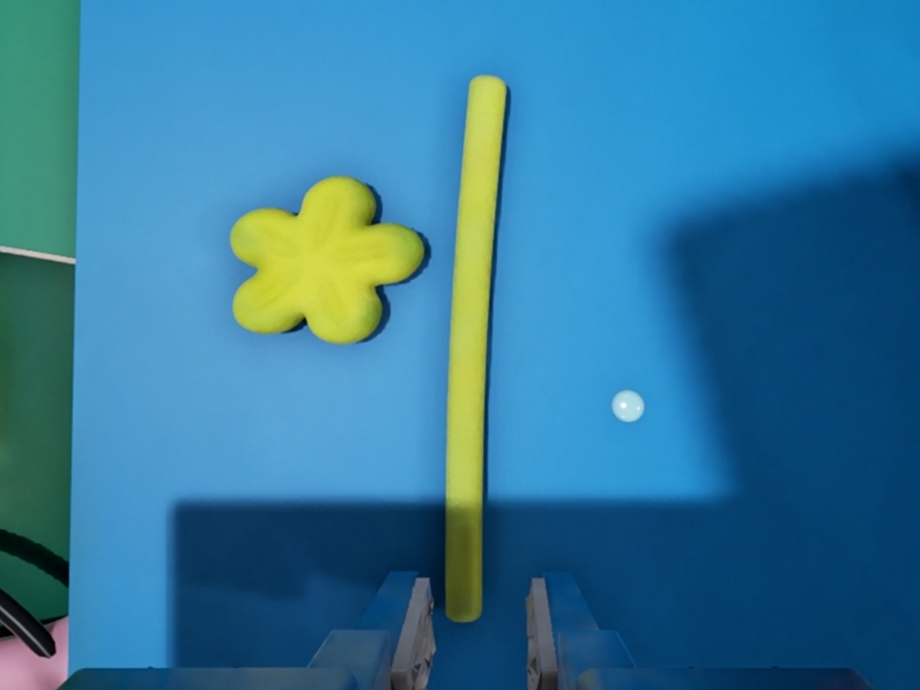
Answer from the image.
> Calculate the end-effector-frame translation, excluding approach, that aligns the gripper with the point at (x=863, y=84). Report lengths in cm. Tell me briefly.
6.9 centimeters right and 9.0 centimeters up, then it's aligned.
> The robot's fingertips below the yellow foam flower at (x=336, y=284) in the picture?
Yes.
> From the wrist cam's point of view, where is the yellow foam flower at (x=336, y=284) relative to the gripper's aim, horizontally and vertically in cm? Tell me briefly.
About 2.5 centimeters left and 5.4 centimeters up.
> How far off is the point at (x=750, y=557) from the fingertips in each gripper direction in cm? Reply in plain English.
To get to the point at (x=750, y=557): 4.9 centimeters right, 0.4 centimeters up and 2.2 centimeters forward.
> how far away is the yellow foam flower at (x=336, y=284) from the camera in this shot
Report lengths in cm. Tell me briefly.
Estimated at 17.0 centimeters.
